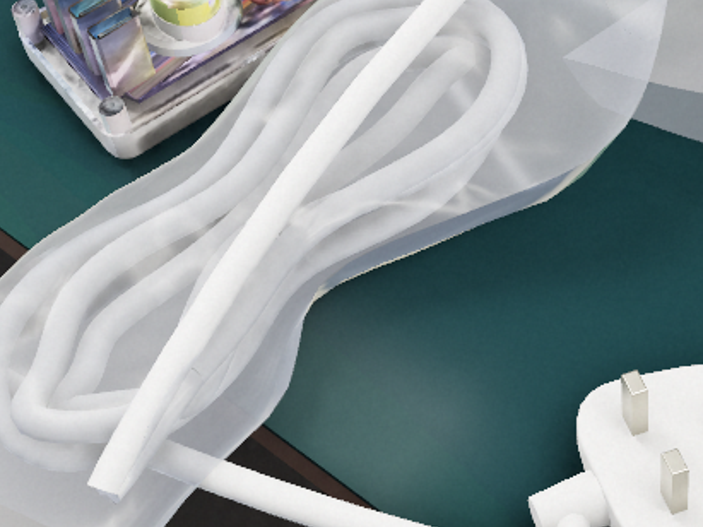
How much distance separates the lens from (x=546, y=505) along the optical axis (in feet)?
1.448

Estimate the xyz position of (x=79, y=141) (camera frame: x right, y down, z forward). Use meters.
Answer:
(-0.079, -0.035, 0.550)

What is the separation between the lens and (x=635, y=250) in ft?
1.646

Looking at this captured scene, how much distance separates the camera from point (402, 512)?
464mm

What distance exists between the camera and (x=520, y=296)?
0.497m

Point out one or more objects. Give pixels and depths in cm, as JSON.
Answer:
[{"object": "power strip", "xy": [168, 29], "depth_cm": 54.0}]

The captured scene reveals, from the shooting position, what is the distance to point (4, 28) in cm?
58.1

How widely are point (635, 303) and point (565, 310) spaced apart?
1.8cm

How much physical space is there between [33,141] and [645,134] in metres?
0.174

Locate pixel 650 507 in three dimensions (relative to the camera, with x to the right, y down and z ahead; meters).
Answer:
(0.067, 0.055, 0.436)

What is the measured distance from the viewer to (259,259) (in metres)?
0.474

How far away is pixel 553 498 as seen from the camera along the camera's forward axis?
1.450 feet

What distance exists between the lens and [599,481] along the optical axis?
44.2 centimetres
